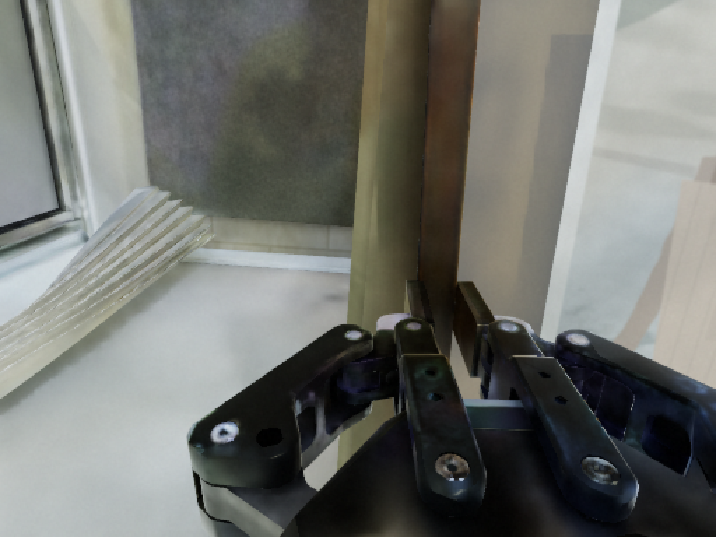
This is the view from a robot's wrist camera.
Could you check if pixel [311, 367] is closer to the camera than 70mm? no
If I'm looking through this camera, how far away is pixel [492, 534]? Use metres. 0.067m
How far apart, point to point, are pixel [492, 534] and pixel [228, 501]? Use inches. 2.0in
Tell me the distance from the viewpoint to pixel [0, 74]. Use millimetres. 704mm
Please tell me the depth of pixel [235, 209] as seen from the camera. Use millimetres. 1066mm
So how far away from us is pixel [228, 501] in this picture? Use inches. 3.3in
